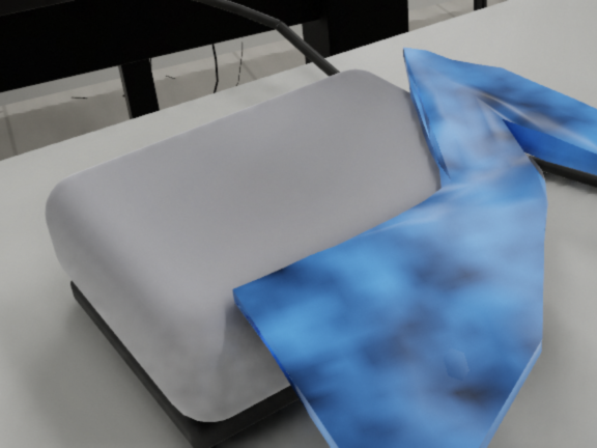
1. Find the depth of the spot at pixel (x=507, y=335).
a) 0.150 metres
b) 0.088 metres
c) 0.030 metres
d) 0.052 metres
a)
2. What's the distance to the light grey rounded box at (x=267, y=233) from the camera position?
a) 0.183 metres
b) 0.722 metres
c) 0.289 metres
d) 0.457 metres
a)
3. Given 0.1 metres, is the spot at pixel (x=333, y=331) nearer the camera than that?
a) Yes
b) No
b)
